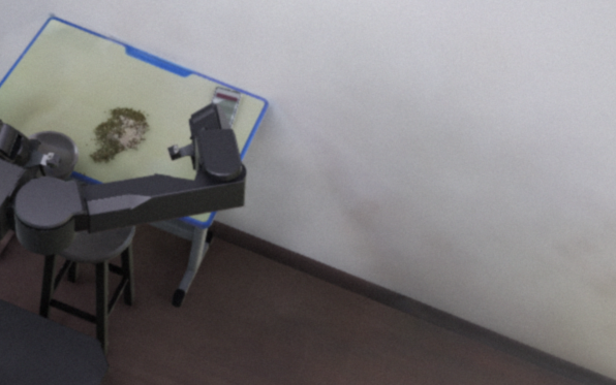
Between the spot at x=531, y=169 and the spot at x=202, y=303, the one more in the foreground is the spot at x=531, y=169.
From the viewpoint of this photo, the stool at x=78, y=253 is 2.5 metres away.
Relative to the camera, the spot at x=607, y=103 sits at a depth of 2.3 metres.
